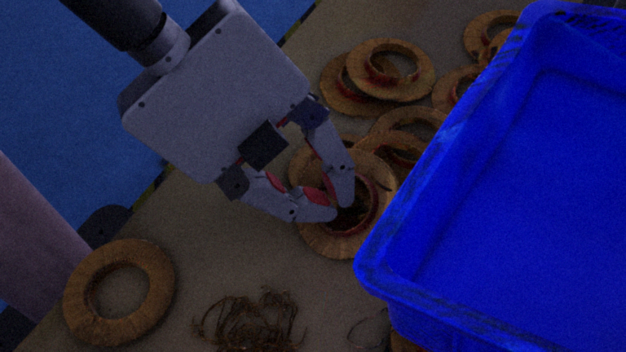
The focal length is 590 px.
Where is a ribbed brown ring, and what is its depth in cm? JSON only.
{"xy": [88, 271], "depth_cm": 71.0}
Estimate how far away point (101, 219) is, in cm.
143.0
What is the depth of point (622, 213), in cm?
65.7
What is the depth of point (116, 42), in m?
0.460
